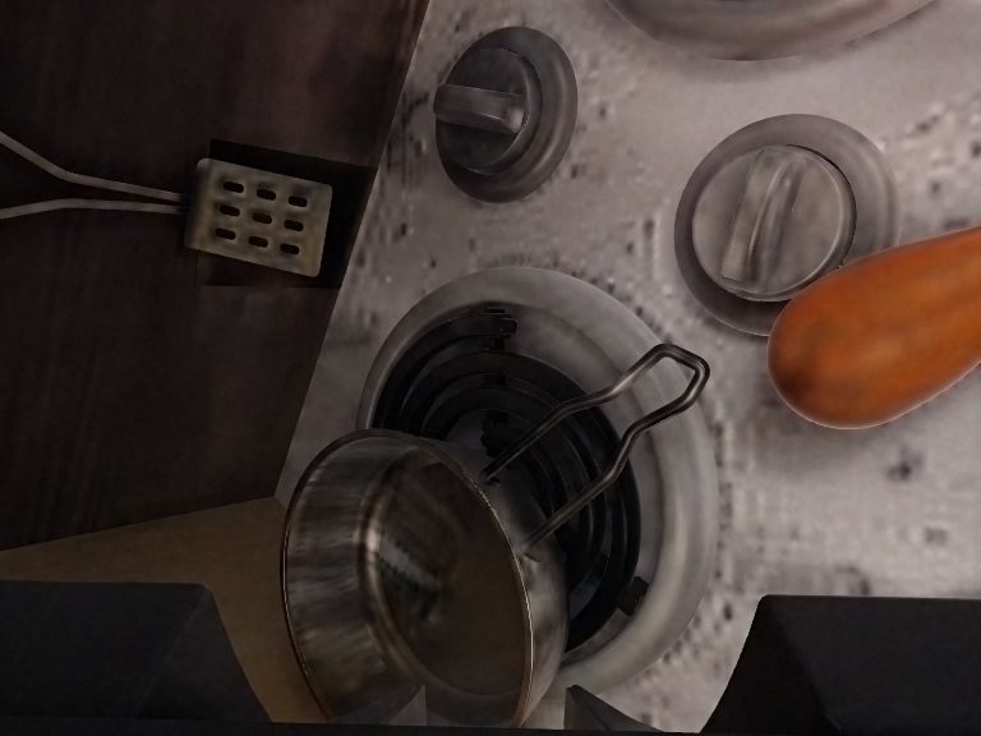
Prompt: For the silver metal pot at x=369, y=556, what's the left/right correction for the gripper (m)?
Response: left by 0.044

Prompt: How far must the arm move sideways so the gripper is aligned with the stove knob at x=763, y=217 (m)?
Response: right by 0.059

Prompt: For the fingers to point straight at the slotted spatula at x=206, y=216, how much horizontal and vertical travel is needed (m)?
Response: left by 0.088, up by 0.072

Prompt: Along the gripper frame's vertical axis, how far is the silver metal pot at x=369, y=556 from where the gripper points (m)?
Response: down by 0.040

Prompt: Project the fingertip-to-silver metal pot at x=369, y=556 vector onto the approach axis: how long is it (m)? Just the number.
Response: 0.090

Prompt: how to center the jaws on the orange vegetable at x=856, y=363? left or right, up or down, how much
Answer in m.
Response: right by 0.070, up by 0.065

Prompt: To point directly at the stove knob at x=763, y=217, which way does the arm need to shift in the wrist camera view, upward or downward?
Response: up

